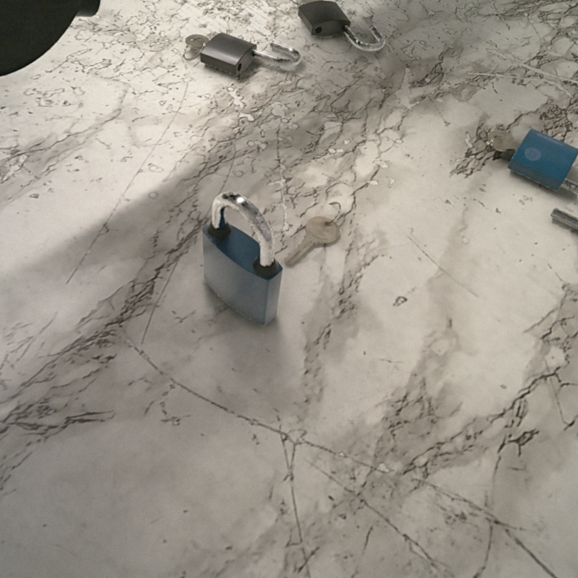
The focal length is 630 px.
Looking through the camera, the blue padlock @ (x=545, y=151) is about 39.9 centimeters away.
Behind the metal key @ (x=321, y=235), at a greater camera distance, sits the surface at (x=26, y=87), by 5.5 centimeters.
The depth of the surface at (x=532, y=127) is 43.9 centimeters.
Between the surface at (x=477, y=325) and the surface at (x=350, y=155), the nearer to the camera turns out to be the surface at (x=477, y=325).
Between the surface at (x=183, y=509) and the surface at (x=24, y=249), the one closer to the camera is the surface at (x=183, y=509).
